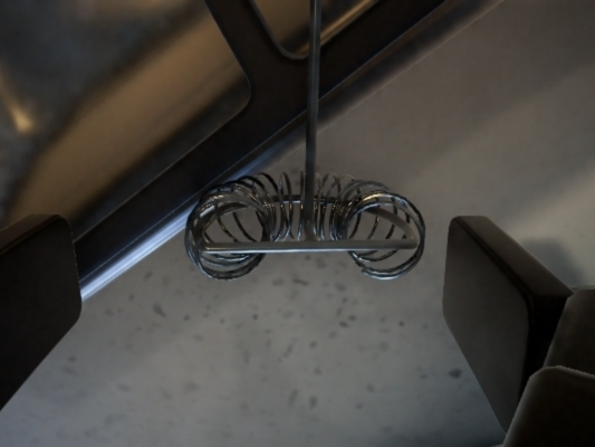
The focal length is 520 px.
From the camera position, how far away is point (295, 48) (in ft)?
0.438

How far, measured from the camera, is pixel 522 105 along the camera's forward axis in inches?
5.93

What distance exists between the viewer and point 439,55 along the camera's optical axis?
147 millimetres

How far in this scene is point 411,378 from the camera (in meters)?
0.183

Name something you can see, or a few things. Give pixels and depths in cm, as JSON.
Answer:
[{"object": "wire coil utensil", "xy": [237, 249], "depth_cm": 10.4}]

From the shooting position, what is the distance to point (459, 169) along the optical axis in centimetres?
15.8

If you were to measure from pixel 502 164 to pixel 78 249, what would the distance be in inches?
4.78

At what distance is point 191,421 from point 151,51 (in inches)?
5.25

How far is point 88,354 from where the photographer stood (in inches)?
7.30

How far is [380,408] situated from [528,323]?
136 millimetres

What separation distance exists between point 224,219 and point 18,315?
0.290 feet

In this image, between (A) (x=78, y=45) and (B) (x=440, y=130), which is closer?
(B) (x=440, y=130)

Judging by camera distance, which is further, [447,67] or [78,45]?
[78,45]

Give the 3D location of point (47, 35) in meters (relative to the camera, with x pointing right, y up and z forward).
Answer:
(-0.086, 0.065, 0.179)

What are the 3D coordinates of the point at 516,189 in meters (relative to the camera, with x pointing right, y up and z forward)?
(0.068, 0.011, 0.159)

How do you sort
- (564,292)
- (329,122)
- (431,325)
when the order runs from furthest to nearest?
(431,325) > (329,122) > (564,292)

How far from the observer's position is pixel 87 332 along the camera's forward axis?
0.182 metres

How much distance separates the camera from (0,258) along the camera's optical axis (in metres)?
0.077
